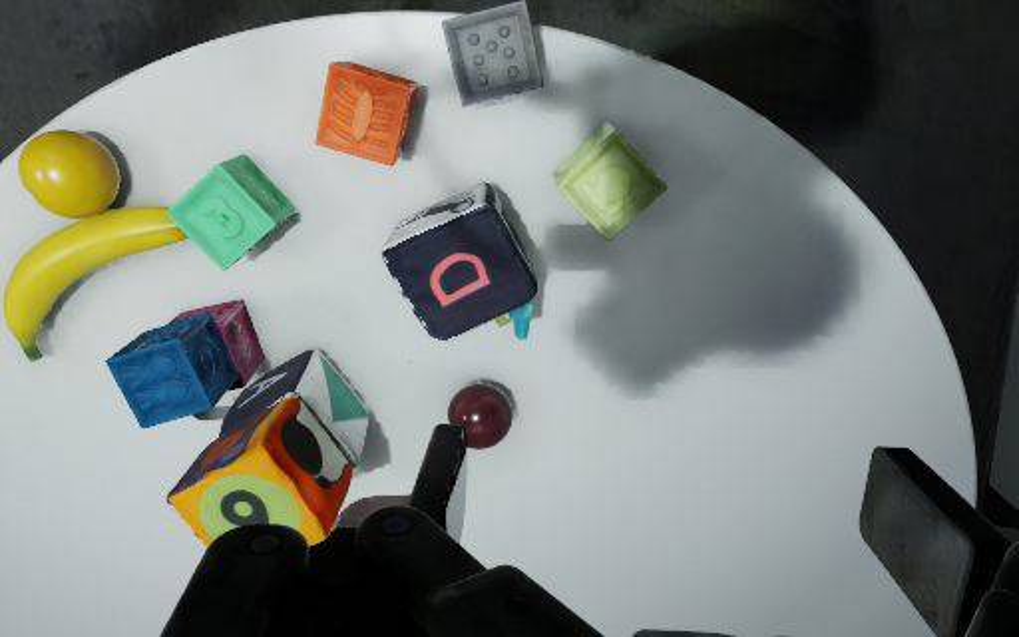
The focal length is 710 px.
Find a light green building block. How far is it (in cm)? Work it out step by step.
Pixel: (600, 170)
Opposite edges: (577, 209), (638, 153)
Apparent size = √((638 - 577)² + (209 - 153)²) = 83 px
Real size ≈ 5.5 cm
Distance = focal length · real size / apparent size = 710 · 5.5 / 83 = 47.0 cm
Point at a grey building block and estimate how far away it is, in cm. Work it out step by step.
Pixel: (478, 58)
Opposite edges: (483, 10), (504, 97)
Apparent size = √((504 - 483)² + (97 - 10)²) = 89 px
Real size ≈ 5.4 cm
Distance = focal length · real size / apparent size = 710 · 5.4 / 89 = 43.1 cm
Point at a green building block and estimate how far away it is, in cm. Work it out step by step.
Pixel: (235, 221)
Opposite edges: (195, 244), (266, 177)
Apparent size = √((266 - 195)² + (244 - 177)²) = 98 px
Real size ≈ 7.3 cm
Distance = focal length · real size / apparent size = 710 · 7.3 / 98 = 52.9 cm
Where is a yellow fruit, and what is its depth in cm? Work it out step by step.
Pixel: (74, 172)
Opposite edges: (38, 204), (99, 143)
Apparent size = √((99 - 38)² + (204 - 143)²) = 86 px
Real size ≈ 5.8 cm
Distance = focal length · real size / apparent size = 710 · 5.8 / 86 = 47.9 cm
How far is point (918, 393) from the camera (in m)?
0.603
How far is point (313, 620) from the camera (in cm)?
10.3
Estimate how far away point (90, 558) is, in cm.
65.8
